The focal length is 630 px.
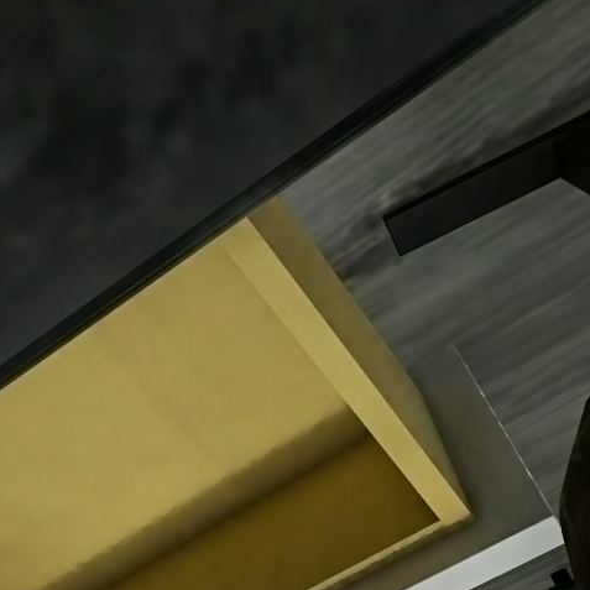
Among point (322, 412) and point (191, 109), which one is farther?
point (322, 412)

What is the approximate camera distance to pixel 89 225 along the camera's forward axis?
0.459 ft

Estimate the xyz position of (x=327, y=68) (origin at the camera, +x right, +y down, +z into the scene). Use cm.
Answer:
(0.6, -4.5, 13.0)

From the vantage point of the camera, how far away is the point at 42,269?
14.3 centimetres

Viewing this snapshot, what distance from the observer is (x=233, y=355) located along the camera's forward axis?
333 millimetres

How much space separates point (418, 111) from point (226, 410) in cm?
77.1

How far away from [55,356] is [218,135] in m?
0.231

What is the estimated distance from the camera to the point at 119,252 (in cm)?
14.3

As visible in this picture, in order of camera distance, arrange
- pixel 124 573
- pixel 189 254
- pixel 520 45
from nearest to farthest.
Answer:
1. pixel 189 254
2. pixel 124 573
3. pixel 520 45

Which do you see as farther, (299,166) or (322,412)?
(322,412)

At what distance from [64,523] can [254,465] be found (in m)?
0.122

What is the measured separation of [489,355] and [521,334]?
69mm

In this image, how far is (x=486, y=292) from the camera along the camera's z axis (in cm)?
113.4

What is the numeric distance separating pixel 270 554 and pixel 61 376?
0.479ft

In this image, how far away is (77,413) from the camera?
0.342 meters

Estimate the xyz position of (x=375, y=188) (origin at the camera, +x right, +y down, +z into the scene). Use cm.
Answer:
(13.0, -17.0, 104.4)

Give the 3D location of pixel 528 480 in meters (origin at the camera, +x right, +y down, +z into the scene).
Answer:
(0.106, 0.084, 0.282)

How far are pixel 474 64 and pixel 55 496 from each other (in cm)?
86.8

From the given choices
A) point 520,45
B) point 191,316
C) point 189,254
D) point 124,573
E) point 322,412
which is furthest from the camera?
point 520,45

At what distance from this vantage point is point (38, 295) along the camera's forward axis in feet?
0.478

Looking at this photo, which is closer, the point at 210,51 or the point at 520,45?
the point at 210,51

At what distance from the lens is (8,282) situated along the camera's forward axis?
0.144 m

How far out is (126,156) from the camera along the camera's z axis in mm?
134
